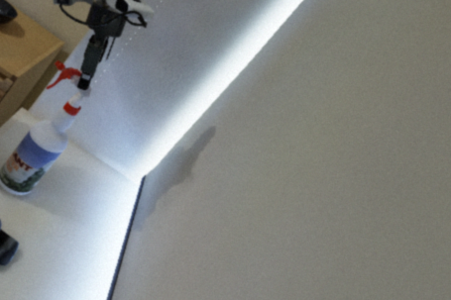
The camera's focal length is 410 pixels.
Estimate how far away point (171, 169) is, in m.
1.076
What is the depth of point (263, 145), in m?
0.705
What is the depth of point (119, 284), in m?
0.824
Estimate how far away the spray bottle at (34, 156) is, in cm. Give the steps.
Real size ~ 22.7 cm
Edges: (8, 191), (67, 112)
Apparent size = sqrt((67 - 8)**2 + (191 - 112)**2) = 99 px
Distance from the camera = focal length * real size / apparent size = 410 * 22.7 / 99 = 94.0 cm
